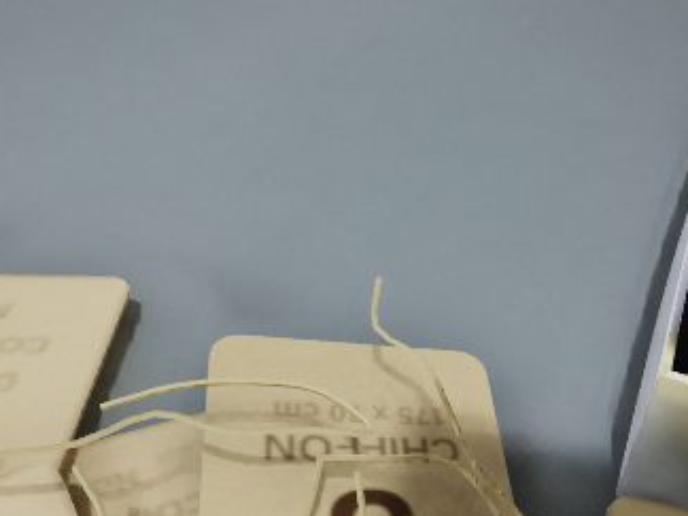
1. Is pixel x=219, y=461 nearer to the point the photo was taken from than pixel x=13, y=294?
yep
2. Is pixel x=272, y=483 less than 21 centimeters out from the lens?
yep
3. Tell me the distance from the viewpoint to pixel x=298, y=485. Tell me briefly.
In camera coordinates, pixel x=298, y=485 has a depth of 11.7 centimeters.
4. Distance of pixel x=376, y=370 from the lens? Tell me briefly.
Measured from the camera, pixel x=376, y=370 is 13.3 centimeters away.
